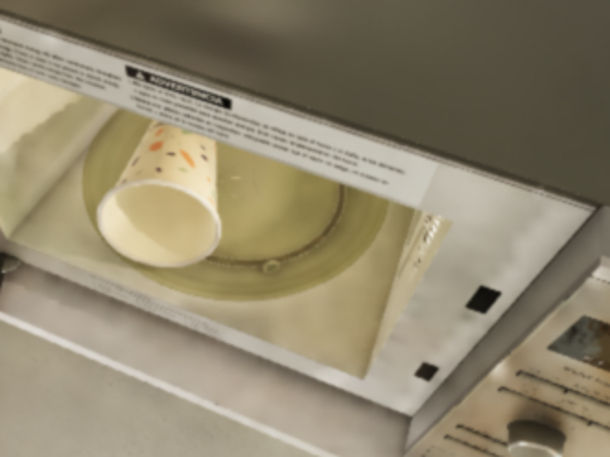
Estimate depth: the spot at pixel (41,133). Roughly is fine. About 46 cm.
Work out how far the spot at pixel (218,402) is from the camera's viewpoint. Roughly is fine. About 43 cm.
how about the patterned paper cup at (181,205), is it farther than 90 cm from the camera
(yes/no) No.
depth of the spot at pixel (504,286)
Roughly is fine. About 28 cm.
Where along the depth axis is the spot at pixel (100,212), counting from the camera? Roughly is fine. About 39 cm.
